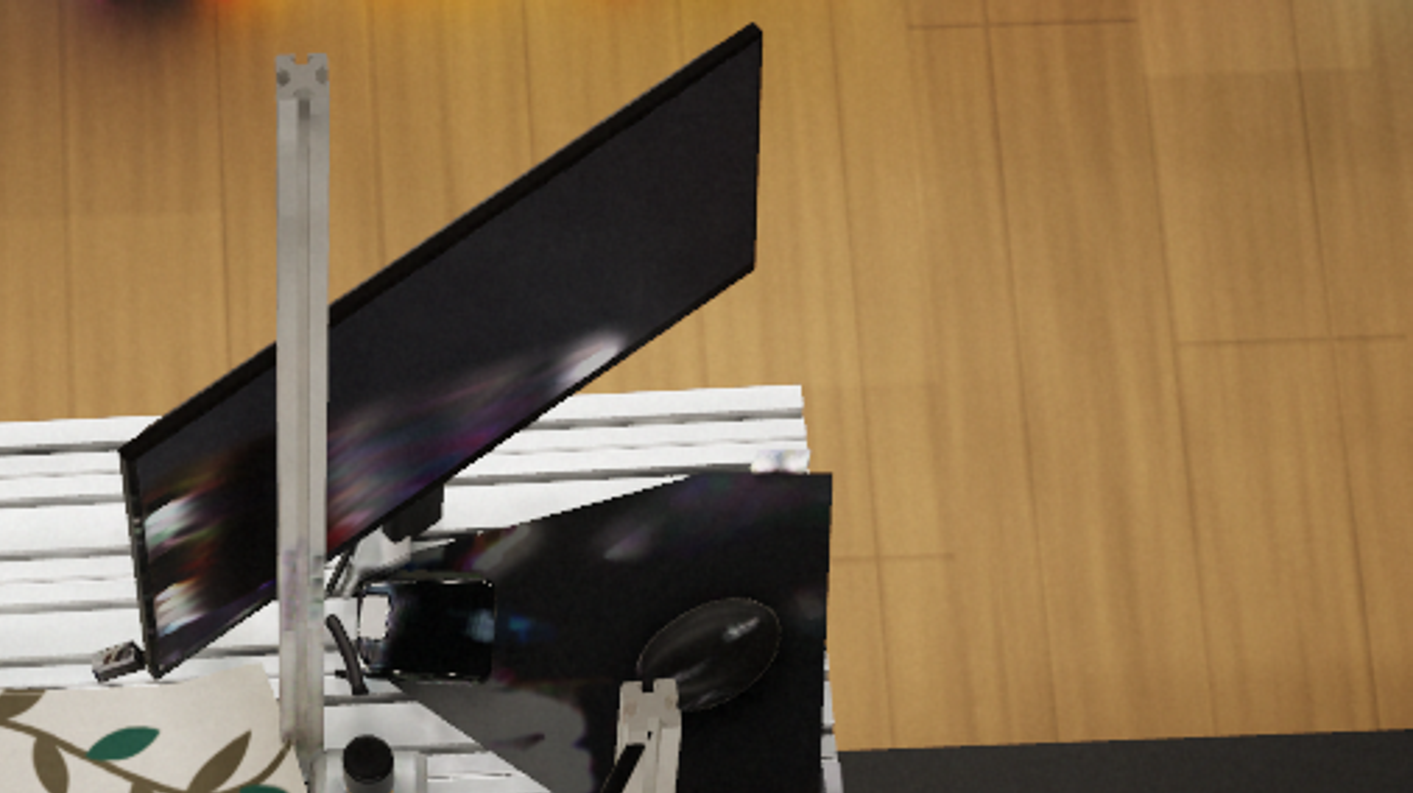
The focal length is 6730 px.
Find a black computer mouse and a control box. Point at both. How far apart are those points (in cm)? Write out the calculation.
Black computer mouse: pixel (705, 671), depth ≈ 447.3 cm
Control box: pixel (386, 791), depth ≈ 438.5 cm
Offset in the image plane ≈ 22.4 cm
Depth offset = 447.3 - 438.5 = 8.8 cm
Distance = sqrt(offset in the image plane^2 + depth offset^2) = sqrt(22.4^2 + 8.8^2) = 24.1 cm
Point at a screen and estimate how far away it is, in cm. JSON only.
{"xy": [571, 238], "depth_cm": 425.9}
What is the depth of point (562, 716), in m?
4.49
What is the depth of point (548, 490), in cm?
457.5
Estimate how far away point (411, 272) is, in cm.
414.8
